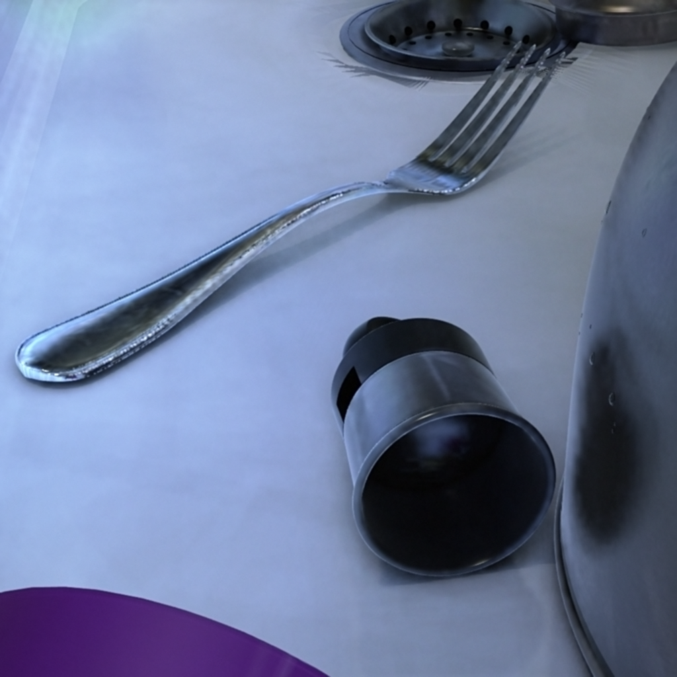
**Question:** Please estimate how far the silver fork at pixel (104, 341) lies from the spot at (583, 646). [cm] Tell me briefly.
**Answer:** Best guess: 15.1cm.

**Question:** Report the point-to-point distance between the spot at (475, 365) and the spot at (659, 596). [cm] Tell me briefly.
**Answer:** It's about 7.0cm.

**Question:** Next: the spot at (583, 646) or the silver fork at pixel (104, 341), which is closer to the camera? Tell me briefly.
**Answer:** Going with the spot at (583, 646).

**Question:** Is the spot at (475, 365) in excess of 10cm from the lens?
**Answer:** yes

